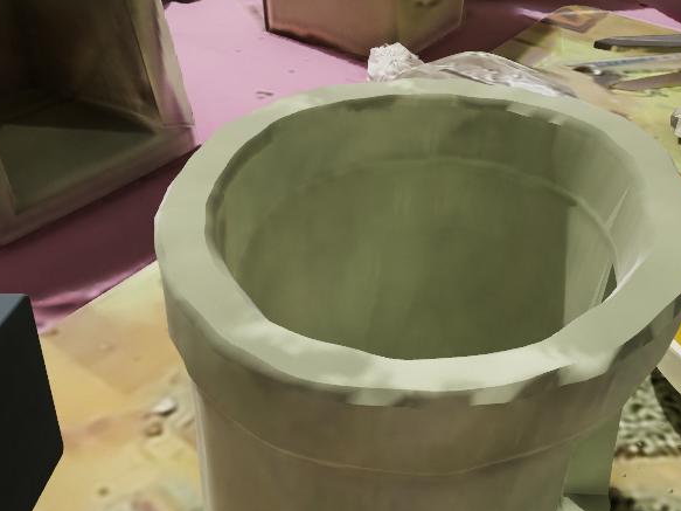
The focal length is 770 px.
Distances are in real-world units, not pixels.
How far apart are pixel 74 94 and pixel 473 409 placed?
0.798ft

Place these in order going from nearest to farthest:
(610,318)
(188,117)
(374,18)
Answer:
(610,318)
(188,117)
(374,18)

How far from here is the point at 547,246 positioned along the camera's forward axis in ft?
0.408

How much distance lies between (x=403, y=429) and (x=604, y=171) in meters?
0.053

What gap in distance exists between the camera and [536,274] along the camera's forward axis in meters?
0.129

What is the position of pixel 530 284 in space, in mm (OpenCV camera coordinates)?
(33, 5, 132)

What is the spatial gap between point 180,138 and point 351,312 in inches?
5.18

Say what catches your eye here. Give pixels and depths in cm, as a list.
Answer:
- grey-green round container (481, 243): 13.5 cm
- grey-green squarish container (42, 48): 27.5 cm

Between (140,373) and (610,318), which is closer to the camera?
(610,318)

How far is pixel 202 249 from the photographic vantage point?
0.089m

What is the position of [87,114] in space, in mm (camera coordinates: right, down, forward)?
(-86, -48, 268)

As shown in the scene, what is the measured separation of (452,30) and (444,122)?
0.238 metres

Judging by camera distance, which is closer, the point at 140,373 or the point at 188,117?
the point at 140,373

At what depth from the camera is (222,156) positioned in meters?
0.106

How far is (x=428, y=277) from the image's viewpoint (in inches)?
5.67

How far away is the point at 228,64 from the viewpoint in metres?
0.318

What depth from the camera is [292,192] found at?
119 mm

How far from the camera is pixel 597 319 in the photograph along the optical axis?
78 millimetres
